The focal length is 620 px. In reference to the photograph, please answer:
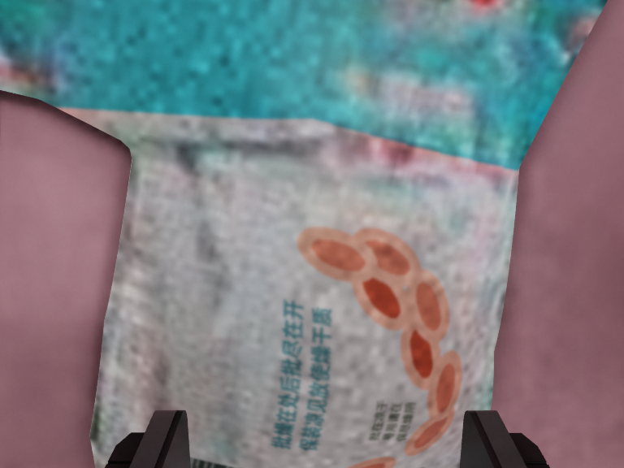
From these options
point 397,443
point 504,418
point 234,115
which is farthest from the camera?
point 504,418

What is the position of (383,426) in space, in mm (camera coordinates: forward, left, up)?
(189, -22, -59)

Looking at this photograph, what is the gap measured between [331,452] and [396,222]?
7.5 cm

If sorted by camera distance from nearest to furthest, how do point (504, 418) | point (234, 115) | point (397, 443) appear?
1. point (234, 115)
2. point (397, 443)
3. point (504, 418)

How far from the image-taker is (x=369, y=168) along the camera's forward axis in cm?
17.3

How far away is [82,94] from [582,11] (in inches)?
5.52

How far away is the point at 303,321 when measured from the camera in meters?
0.177

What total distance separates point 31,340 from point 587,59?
0.198 meters

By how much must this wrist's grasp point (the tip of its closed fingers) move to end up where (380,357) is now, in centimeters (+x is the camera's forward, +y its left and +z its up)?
(3.1, -1.7, 1.5)

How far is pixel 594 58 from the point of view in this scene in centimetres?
18.3

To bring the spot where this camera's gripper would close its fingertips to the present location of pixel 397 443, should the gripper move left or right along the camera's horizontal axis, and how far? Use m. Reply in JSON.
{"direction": "right", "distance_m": 0.024}

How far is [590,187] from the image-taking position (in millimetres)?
194

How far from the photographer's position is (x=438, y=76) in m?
0.173

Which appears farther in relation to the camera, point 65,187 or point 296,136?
point 65,187

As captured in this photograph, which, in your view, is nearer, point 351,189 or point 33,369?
point 351,189

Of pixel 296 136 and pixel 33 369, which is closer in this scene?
pixel 296 136

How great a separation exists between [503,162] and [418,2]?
5.2cm

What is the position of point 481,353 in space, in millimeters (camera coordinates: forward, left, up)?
(196, -53, -37)

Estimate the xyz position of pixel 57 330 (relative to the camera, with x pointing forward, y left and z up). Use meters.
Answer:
(0.210, 0.086, -0.032)

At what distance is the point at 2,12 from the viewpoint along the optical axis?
0.170 meters

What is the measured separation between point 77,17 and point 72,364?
0.114 meters

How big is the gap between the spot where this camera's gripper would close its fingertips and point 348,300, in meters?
0.042

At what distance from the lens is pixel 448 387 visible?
0.627ft

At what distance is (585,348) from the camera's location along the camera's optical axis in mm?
210

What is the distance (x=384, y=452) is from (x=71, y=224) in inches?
4.84

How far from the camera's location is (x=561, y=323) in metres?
0.207

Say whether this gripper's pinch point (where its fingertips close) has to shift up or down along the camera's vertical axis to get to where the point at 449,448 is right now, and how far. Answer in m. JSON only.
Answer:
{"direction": "down", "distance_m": 0.020}
